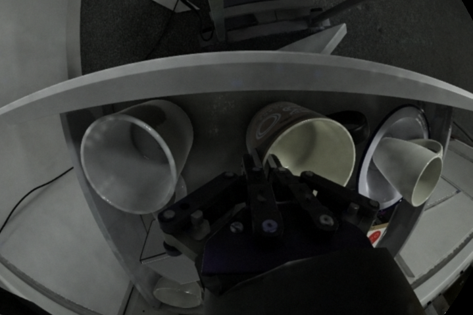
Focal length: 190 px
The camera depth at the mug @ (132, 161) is 21.3 cm.
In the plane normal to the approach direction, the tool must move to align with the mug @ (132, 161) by 13.7 cm to the left and 2.3 cm down.
